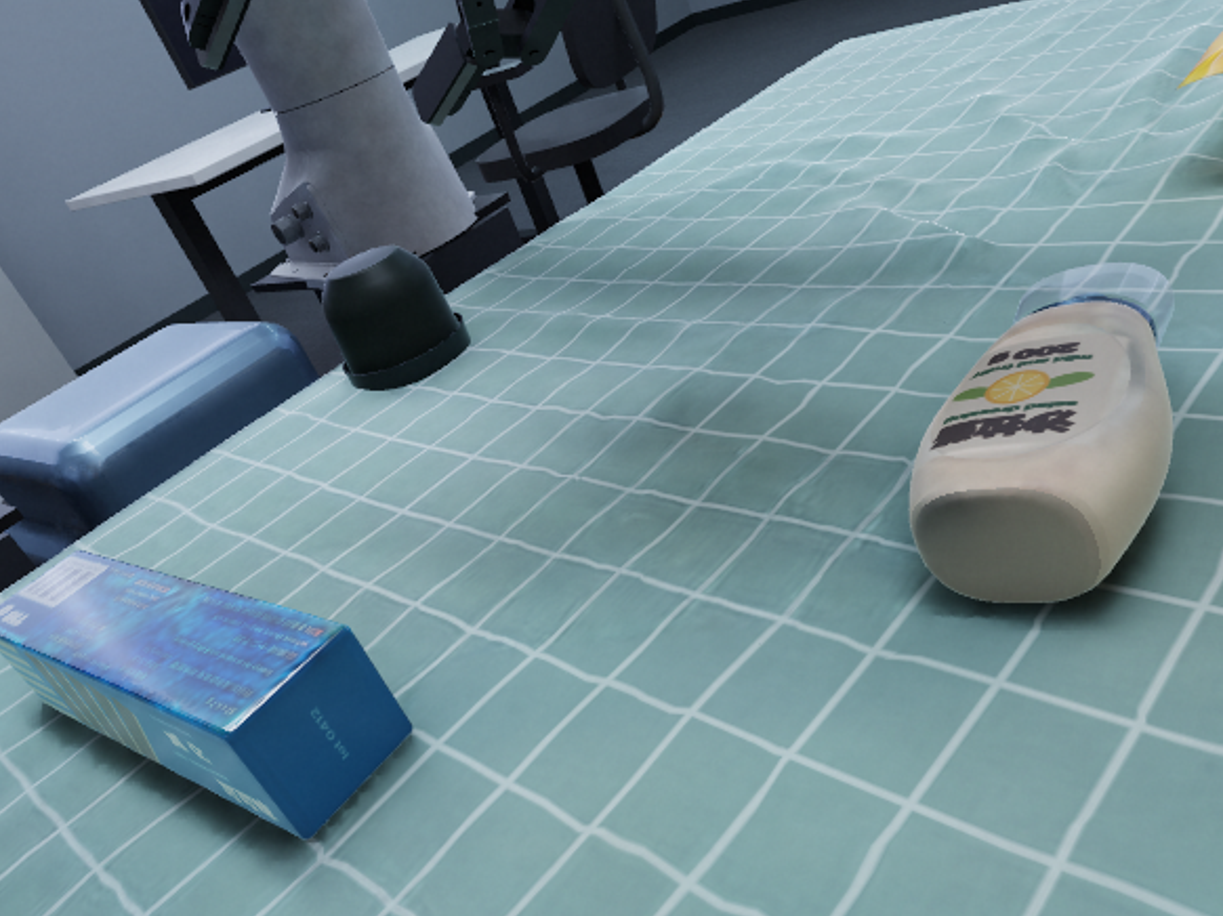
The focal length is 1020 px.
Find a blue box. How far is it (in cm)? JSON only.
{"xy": [280, 751], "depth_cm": 31.0}
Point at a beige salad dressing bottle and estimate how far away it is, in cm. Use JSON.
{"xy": [1089, 448], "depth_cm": 28.6}
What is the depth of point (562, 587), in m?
0.394
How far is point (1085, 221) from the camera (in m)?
0.512
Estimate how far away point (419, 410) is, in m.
0.592
